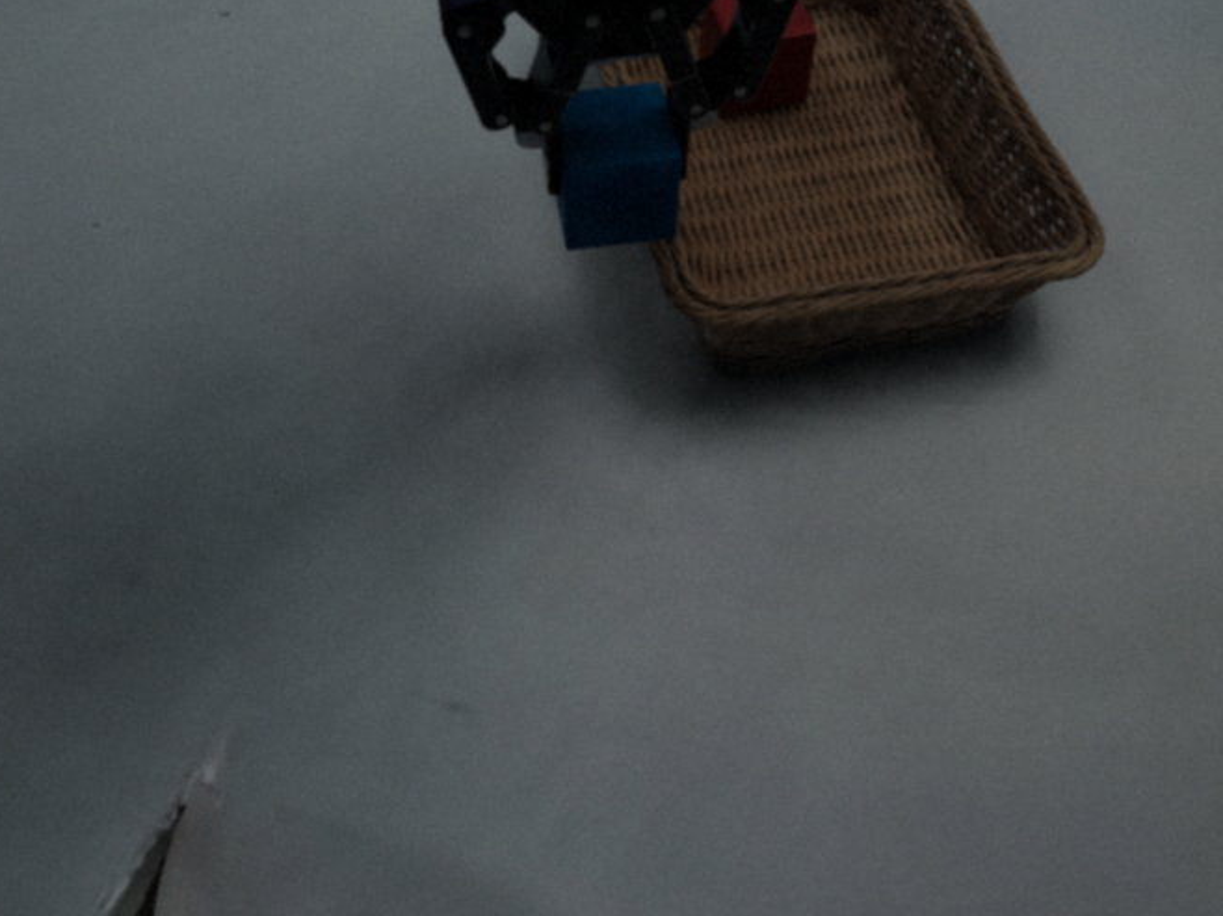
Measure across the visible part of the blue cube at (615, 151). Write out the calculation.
Actual size ≈ 6.8 cm
Endpoints: (608, 87), (626, 242)
Size in the image = √((626 − 608)² + (242 − 87)²) = 156 px
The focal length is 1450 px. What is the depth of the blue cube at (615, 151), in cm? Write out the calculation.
Distance = focal length × actual size ÷ size in the image = 1450 × 6.8 ÷ 156 = 63.2 cm
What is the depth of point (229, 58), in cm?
86.3
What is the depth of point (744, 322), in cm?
63.7
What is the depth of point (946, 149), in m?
0.771
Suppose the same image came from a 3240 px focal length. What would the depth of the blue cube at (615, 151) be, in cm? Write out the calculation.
Distance = focal length × actual size ÷ size in the image = 3240 × 6.8 ÷ 156 = 141.2 cm
